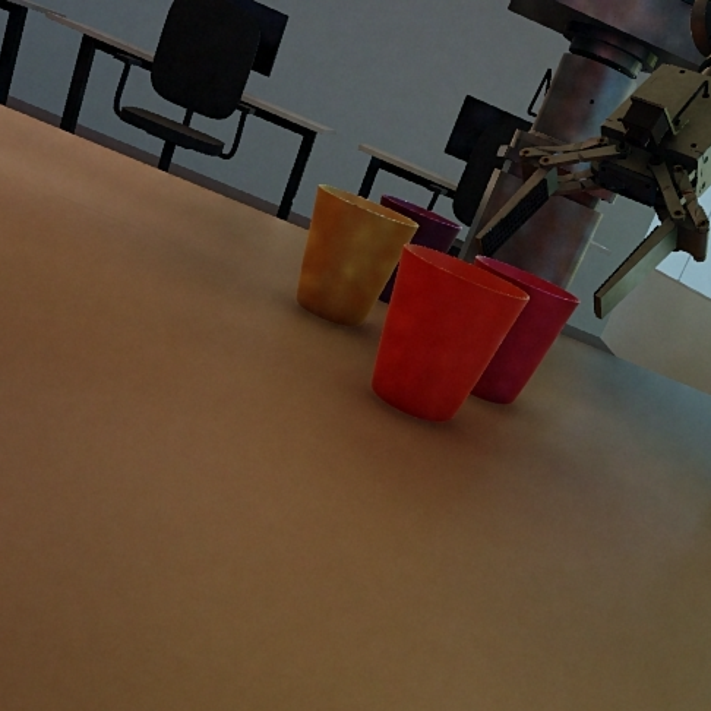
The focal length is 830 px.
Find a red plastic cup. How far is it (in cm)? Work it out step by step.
Location: (433, 326)
Edges: (386, 318), (490, 359)
Apparent size = sqrt((490 - 386)^2 + (359 - 318)^2) = 112 px
Real size: about 6.3 cm
Depth = focal length * real size / apparent size = 830 * 6.3 / 112 = 46.7 cm
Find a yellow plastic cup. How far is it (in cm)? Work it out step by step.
Location: (340, 256)
Edges: (306, 243), (390, 277)
Apparent size = sqrt((390 - 306)^2 + (277 - 243)^2) = 91 px
Real size: about 6.4 cm
Depth = focal length * real size / apparent size = 830 * 6.4 / 91 = 58.4 cm
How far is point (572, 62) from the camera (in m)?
1.01
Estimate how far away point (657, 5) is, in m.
0.94
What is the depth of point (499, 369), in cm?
55.6
